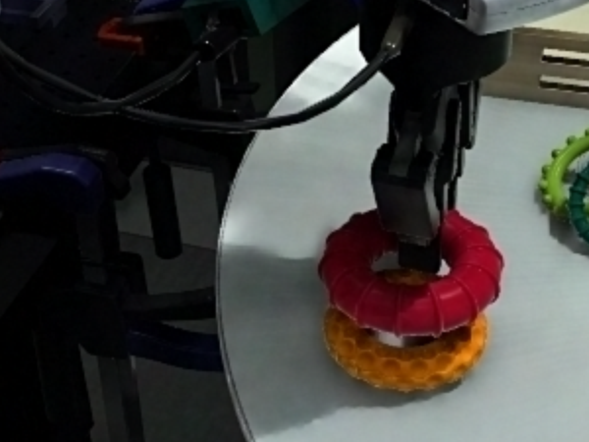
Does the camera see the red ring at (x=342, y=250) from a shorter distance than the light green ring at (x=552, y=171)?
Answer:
yes
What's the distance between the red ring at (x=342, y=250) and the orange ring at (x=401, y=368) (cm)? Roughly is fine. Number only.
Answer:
7
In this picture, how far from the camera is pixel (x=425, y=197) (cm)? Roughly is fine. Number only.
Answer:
68
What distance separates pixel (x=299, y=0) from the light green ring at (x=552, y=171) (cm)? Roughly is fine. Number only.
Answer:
29
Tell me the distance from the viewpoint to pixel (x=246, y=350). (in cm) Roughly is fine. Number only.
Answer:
78
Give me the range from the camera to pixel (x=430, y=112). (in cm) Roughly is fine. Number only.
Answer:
68
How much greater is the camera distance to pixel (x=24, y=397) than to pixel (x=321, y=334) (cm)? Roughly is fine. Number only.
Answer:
38
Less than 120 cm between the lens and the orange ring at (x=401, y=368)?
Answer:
yes
